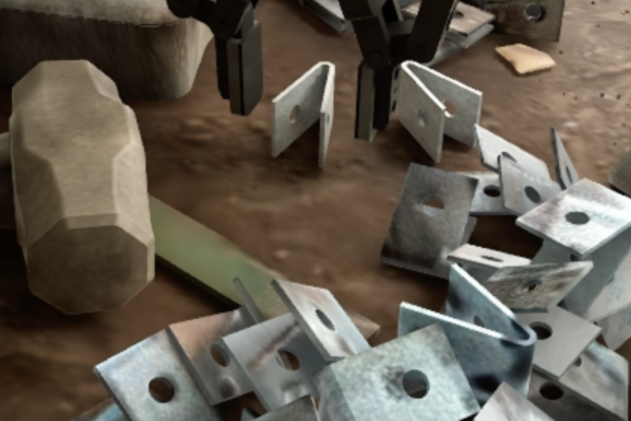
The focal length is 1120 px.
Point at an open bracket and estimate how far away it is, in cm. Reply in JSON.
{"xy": [553, 351], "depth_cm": 36.6}
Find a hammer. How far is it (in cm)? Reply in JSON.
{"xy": [62, 191], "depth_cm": 37.5}
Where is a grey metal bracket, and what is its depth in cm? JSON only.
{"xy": [304, 96], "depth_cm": 50.0}
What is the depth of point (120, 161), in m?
0.397
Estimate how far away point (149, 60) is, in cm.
50.9
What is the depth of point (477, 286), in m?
0.349
